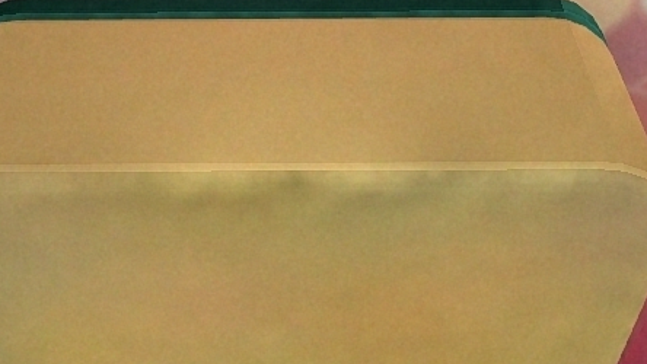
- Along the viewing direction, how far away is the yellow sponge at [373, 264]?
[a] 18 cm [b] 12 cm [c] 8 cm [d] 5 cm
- [c] 8 cm
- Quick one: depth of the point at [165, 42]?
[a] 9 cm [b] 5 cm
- [a] 9 cm
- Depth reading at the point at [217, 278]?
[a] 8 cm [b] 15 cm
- [a] 8 cm
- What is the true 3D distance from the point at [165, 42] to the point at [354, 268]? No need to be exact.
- 3 cm
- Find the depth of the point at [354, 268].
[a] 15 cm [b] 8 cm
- [b] 8 cm
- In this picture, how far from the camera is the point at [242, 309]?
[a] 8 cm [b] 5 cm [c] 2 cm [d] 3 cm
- [a] 8 cm
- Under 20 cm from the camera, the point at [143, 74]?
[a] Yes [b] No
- [a] Yes
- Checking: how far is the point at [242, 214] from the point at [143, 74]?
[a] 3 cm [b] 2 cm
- [b] 2 cm
